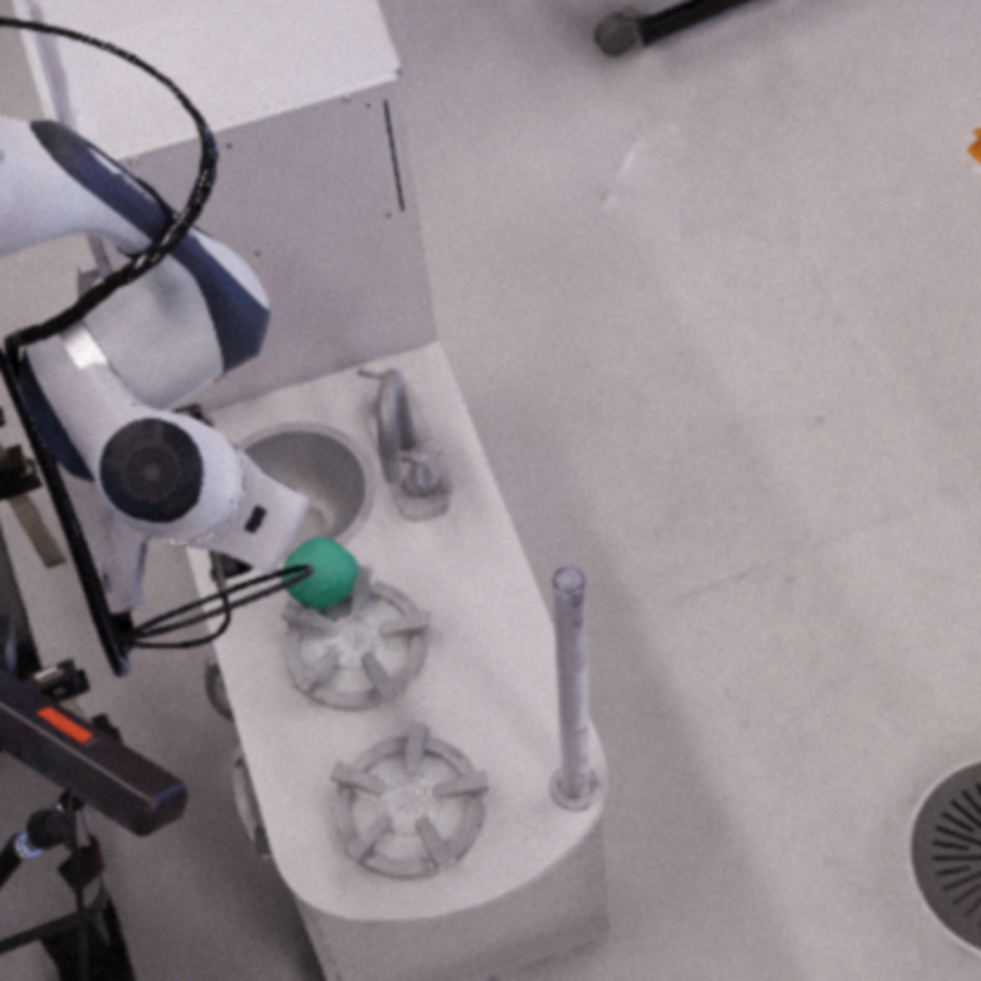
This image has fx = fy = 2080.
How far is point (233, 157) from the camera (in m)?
1.81
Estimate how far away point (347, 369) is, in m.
2.10
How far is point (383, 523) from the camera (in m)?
1.99
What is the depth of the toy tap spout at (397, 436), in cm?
191.4
